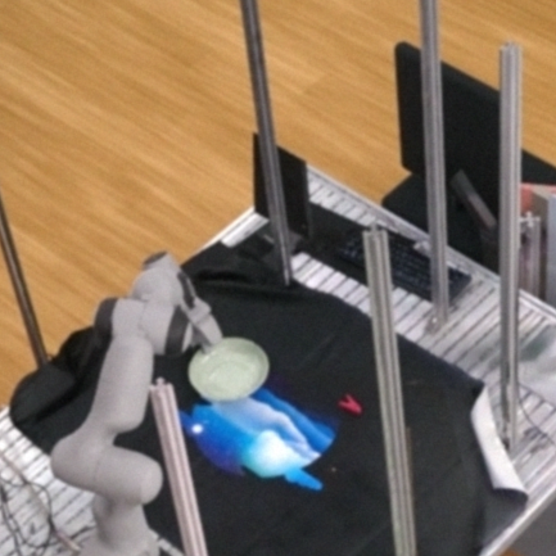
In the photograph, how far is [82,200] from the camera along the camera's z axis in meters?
6.036

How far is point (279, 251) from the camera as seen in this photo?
15.115ft

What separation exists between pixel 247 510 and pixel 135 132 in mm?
2315

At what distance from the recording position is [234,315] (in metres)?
4.630

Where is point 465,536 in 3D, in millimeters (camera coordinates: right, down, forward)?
(431, 593, 4113)

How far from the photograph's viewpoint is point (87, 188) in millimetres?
6075

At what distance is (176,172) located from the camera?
6084 mm

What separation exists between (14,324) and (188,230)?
0.653 m

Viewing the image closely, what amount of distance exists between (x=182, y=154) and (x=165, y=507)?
6.983ft

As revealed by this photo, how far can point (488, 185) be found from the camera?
5.005 m

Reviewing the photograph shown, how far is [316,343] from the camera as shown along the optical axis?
454.0cm

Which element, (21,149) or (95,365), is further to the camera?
(21,149)

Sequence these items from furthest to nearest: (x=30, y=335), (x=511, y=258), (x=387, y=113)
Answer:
(x=387, y=113) → (x=30, y=335) → (x=511, y=258)

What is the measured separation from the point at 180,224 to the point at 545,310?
5.613ft

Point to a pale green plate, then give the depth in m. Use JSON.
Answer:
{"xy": [239, 361], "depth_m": 4.524}

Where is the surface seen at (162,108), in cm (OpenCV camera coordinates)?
(-40.6, -59.6, 630.8)

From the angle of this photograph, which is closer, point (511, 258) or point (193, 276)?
point (511, 258)

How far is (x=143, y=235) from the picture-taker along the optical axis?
19.357ft
